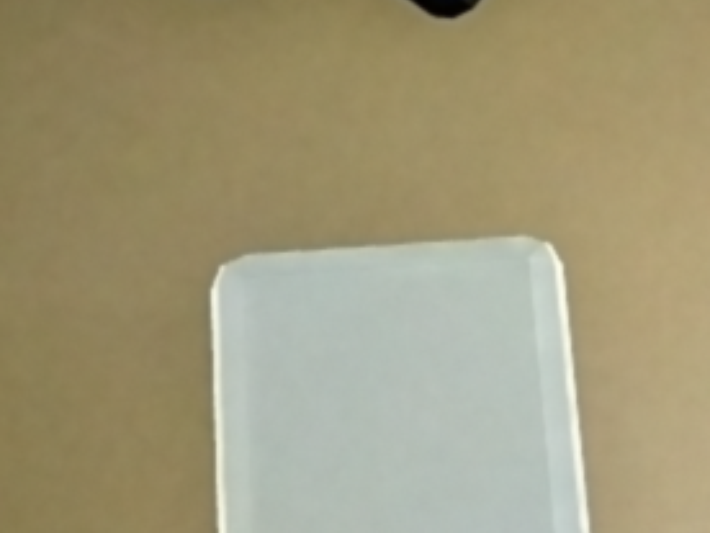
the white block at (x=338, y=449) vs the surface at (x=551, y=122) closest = white block at (x=338, y=449)
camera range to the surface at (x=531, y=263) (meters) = 0.19
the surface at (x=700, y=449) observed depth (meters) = 0.20
